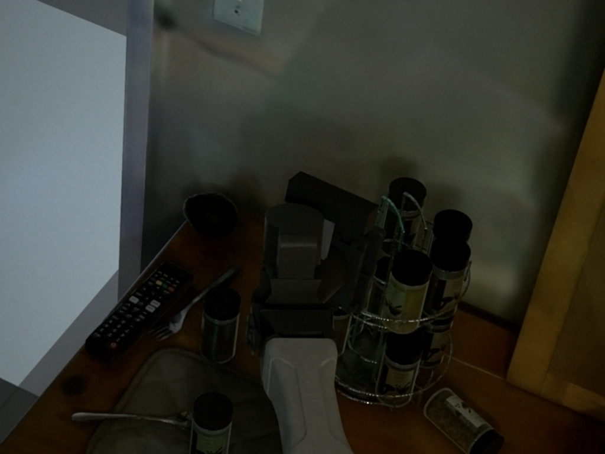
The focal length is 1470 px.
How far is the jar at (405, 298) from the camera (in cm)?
162.1
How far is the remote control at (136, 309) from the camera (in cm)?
182.8
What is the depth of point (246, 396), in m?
1.71
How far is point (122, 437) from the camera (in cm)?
164.7
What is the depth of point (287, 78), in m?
1.79
